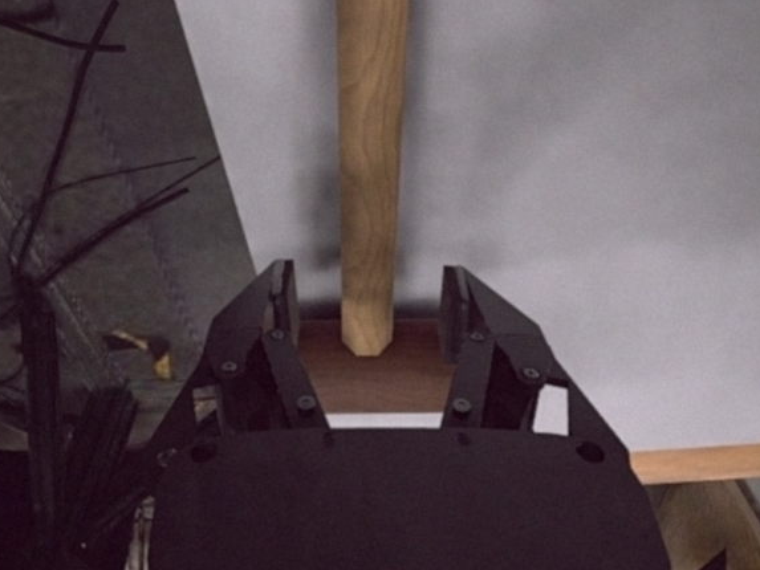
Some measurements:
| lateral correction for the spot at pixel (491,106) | right |
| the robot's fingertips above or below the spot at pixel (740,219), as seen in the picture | below |
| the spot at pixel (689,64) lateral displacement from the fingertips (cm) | 9.3 to the right |
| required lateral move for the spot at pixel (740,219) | right |
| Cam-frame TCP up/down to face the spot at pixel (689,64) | up |
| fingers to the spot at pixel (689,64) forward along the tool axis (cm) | 0.8 |
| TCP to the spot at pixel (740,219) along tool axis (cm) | 1.8 |
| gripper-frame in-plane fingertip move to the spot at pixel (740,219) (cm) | 13.3 to the right; 1.9 up |
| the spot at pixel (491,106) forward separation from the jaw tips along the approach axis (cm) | 1.0 |
